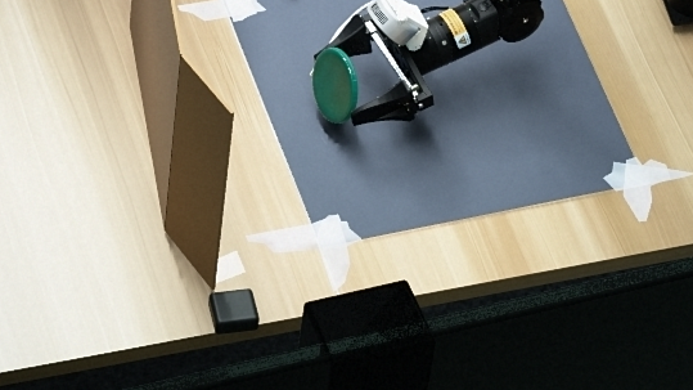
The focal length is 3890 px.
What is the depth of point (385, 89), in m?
4.585
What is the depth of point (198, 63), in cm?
458.8
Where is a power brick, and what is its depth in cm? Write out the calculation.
Position in the image: (244, 313)
Endpoints: (211, 314), (257, 308)
Span in the image = √((257 - 211)² + (314 - 308)²) = 46 px
Physical span ≈ 5.2 cm
Depth = focal length × physical span / span in the image = 3890 × 5.2 / 46 = 439.7 cm
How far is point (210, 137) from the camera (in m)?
4.204
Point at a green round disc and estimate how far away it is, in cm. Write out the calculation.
Position in the image: (334, 67)
Endpoints: (334, 47), (334, 123)
Span in the image = 123 - 47 = 76 px
Physical span ≈ 8.8 cm
Depth = focal length × physical span / span in the image = 3890 × 8.8 / 76 = 450.4 cm
